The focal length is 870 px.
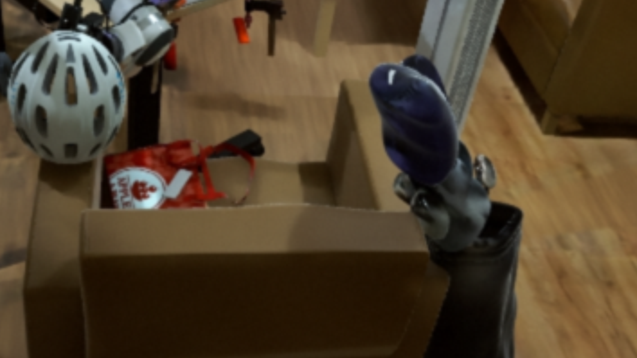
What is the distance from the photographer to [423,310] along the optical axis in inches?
66.18

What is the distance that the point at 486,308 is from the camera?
5.546ft

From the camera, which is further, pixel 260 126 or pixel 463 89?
pixel 260 126

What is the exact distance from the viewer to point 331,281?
1.48 m

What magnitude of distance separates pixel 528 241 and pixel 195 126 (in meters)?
1.18

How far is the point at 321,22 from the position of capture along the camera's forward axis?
10.949 feet

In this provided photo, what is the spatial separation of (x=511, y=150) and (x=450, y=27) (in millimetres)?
1154

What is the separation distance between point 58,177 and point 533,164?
1922mm

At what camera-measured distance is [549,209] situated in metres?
2.94

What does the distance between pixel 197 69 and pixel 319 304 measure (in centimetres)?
189.5

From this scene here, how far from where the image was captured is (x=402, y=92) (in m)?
1.38

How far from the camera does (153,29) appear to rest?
6.208 feet

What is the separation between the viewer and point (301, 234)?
4.741 feet

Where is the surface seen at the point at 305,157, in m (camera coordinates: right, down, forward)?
(-0.045, -0.073, 2.951)

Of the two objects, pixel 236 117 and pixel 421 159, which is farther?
pixel 236 117

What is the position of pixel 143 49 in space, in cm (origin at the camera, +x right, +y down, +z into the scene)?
(-37.0, -27.4, 185.8)

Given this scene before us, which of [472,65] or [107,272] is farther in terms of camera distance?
[472,65]
